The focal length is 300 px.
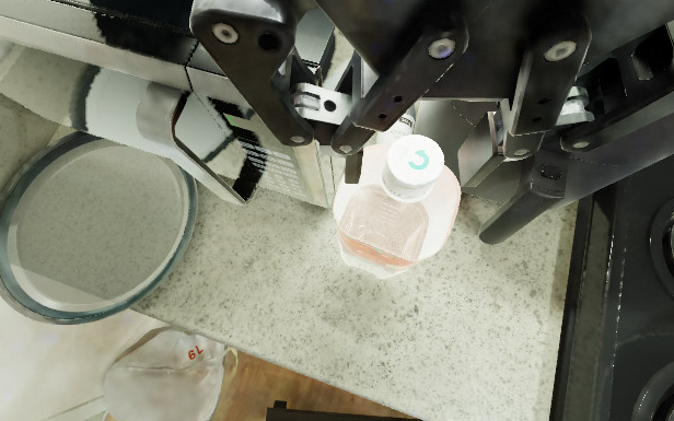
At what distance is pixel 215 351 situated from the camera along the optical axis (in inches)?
42.26

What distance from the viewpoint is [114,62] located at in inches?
9.01

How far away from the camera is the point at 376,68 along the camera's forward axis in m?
0.08

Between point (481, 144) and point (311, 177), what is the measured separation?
8.42 inches

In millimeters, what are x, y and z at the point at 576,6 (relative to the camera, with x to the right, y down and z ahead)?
(49, -42, 63)

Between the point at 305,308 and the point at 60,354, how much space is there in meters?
0.67

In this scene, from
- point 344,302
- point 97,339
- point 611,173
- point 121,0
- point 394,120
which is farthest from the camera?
point 97,339

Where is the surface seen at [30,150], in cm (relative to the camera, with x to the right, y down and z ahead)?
(-49.8, -9.7, 49.4)

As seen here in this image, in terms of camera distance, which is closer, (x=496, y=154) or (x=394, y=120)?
(x=394, y=120)

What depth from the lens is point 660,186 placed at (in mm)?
410

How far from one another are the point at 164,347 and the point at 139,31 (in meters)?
1.00

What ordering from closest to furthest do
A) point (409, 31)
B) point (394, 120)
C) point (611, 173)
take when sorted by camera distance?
point (409, 31), point (394, 120), point (611, 173)

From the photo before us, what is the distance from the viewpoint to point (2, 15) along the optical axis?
0.23 metres

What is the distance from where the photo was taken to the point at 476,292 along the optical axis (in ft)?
1.41

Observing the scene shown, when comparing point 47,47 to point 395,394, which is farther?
point 395,394

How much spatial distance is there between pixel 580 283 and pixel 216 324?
508mm

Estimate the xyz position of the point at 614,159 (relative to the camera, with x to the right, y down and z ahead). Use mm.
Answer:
(272, -50, 298)

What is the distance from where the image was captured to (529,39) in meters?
0.07

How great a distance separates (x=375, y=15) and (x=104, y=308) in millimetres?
518

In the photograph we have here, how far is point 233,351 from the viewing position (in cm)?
121.6

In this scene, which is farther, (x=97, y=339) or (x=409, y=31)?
(x=97, y=339)

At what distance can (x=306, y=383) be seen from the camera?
3.859 ft

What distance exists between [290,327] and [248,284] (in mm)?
86
